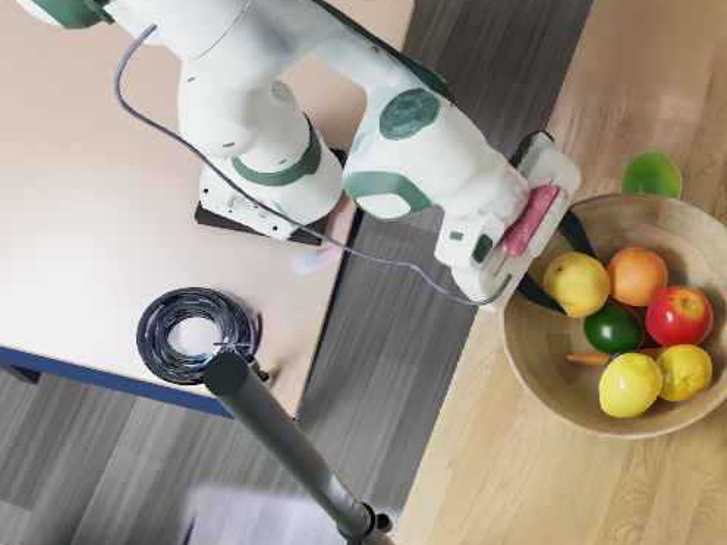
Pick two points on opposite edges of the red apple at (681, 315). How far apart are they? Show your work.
True span: about 8.1 cm
Opposite edges: (644, 320), (712, 312)
Span in pixels = sqrt((712 - 644)^2 + (320 - 312)^2) = 68 px
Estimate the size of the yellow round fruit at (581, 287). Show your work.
True span: about 8.0 cm
Opposite edges: (554, 260), (600, 306)
Span in pixels = sqrt((600 - 554)^2 + (306 - 260)^2) = 65 px
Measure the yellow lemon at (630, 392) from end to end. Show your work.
True span: about 7.5 cm
Opposite edges: (630, 353), (630, 416)
Span in pixels = 416 - 353 = 63 px
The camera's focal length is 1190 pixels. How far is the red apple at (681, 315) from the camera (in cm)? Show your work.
Depth = focal length * true span / span in pixels = 1190 * 8.1 / 68 = 141.8 cm
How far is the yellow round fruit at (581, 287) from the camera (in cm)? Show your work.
Depth = focal length * true span / span in pixels = 1190 * 8.0 / 65 = 146.5 cm
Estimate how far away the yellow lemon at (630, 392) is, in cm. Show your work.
Depth = focal length * true span / span in pixels = 1190 * 7.5 / 63 = 141.7 cm
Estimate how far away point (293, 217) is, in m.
1.762
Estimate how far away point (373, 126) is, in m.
1.326
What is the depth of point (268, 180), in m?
1.679
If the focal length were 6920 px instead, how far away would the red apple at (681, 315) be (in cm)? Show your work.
Depth = focal length * true span / span in pixels = 6920 * 8.1 / 68 = 824.3 cm
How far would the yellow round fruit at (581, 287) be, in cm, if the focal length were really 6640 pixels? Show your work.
Depth = focal length * true span / span in pixels = 6640 * 8.0 / 65 = 817.2 cm
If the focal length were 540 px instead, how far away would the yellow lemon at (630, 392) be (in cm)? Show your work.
Depth = focal length * true span / span in pixels = 540 * 7.5 / 63 = 64.3 cm
